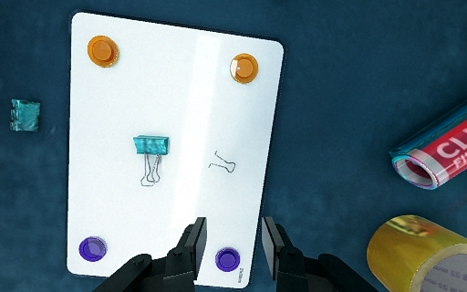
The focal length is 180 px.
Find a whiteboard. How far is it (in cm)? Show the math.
Pixel: (153, 75)
Opposite edges: (66, 140), (268, 170)
Apparent size = √((268 − 66)² + (170 − 140)²) = 204 px
Real size ≈ 22.7 cm
Distance from the camera = focal length × real size ÷ apparent size = 180 × 22.7 ÷ 204 = 20.0 cm
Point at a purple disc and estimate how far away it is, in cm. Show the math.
Pixel: (228, 262)
Opposite edges: (215, 259), (239, 259)
Apparent size = 239 − 215 = 24 px
Real size ≈ 2.9 cm
Distance from the camera = focal length × real size ÷ apparent size = 180 × 2.9 ÷ 24 = 21.8 cm
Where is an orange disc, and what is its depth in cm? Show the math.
Pixel: (245, 62)
Opposite edges: (243, 52), (243, 83)
Apparent size = 83 − 52 = 31 px
Real size ≈ 3.1 cm
Distance from the camera = focal length × real size ÷ apparent size = 180 × 3.1 ÷ 31 = 18.0 cm
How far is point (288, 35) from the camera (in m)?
0.193
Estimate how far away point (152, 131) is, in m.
0.196
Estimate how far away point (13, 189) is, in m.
0.205
